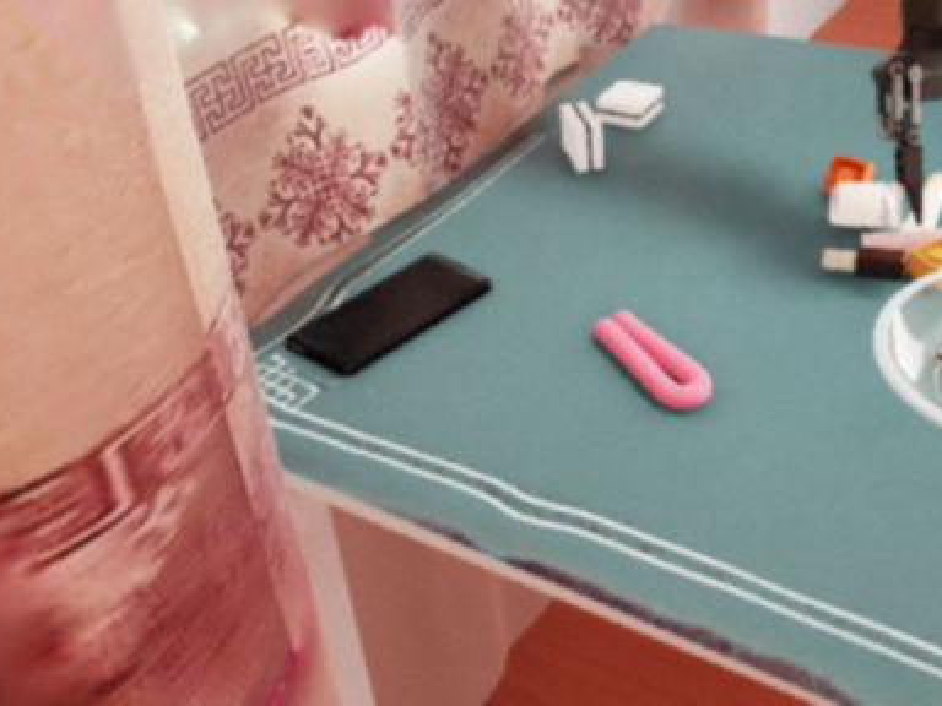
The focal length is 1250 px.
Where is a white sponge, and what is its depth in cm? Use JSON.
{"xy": [624, 104], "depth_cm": 125.2}
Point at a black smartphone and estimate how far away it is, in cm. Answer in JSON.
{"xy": [349, 344], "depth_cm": 99.4}
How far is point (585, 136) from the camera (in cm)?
117.7
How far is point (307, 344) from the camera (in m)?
1.001
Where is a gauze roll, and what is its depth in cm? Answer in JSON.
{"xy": [881, 204], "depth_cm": 103.3}
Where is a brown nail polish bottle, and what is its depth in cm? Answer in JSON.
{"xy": [879, 268], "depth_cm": 98.6}
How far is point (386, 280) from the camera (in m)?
1.065
